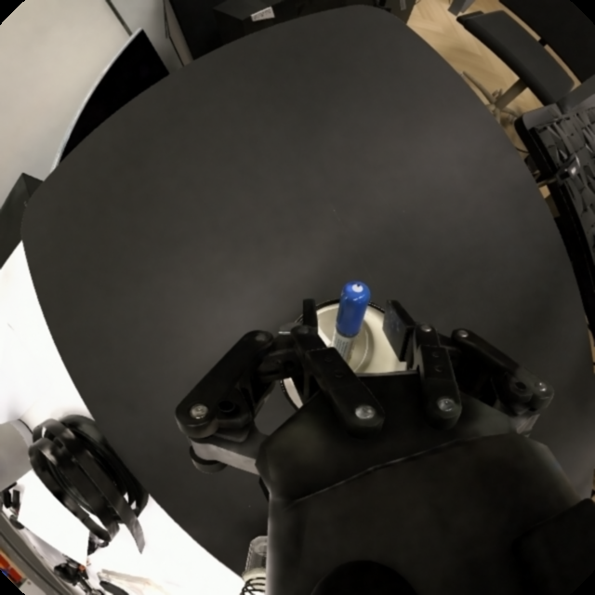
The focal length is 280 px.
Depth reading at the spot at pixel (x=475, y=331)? 273mm
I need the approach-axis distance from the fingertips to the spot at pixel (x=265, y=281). 104mm
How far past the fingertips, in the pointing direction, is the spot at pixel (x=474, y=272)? 110mm
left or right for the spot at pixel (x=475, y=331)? Right
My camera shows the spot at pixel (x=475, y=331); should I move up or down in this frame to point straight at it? Down
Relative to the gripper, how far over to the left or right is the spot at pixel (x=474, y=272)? 168mm to the right
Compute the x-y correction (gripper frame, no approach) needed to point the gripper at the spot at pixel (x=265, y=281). 65mm to the left, 17mm down
